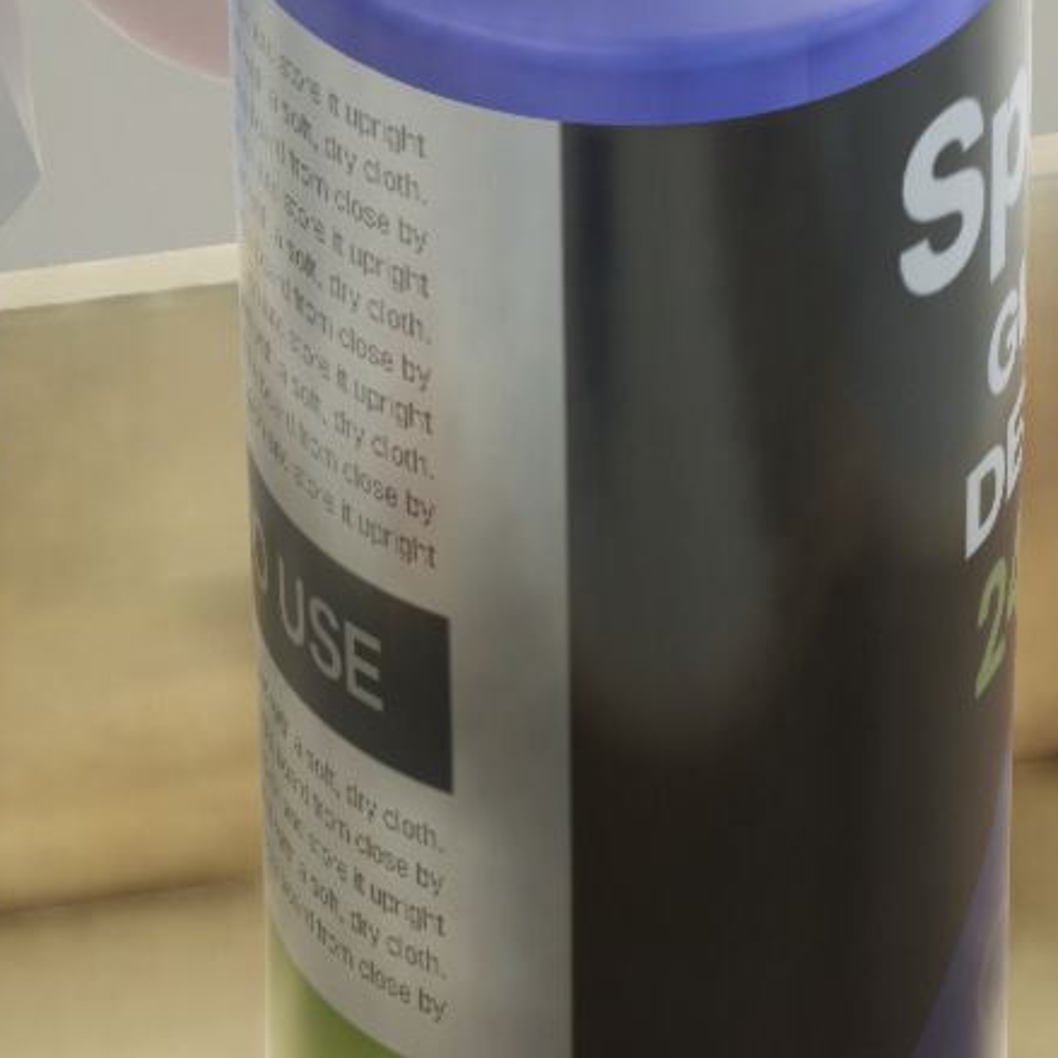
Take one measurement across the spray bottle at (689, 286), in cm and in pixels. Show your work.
Actual size: about 4.9 cm
Opposite edges: (239, 286), (1026, 286)
Size in pixels = 1026 - 239 = 787 px
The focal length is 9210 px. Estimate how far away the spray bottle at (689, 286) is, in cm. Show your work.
Distance from the camera = focal length * actual size / size in pixels = 9210 * 4.9 / 787 = 57.3 cm
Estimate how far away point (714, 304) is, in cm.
55.8
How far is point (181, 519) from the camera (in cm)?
67.2
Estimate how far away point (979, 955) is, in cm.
60.8
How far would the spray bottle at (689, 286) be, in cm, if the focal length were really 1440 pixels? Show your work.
Distance from the camera = focal length * actual size / size in pixels = 1440 * 4.9 / 787 = 9.0 cm
